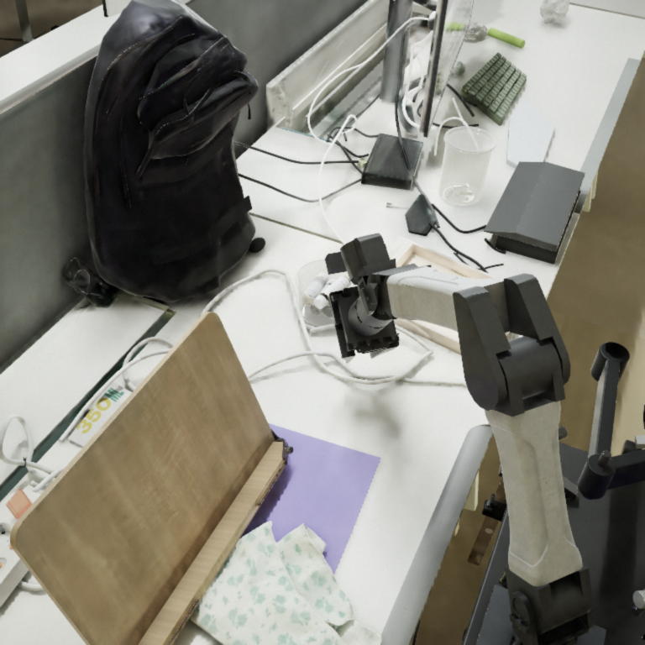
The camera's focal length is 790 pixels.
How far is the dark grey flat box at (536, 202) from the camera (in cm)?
169.1
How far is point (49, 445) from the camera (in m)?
1.320
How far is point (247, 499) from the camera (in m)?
1.089
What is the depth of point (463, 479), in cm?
118.1
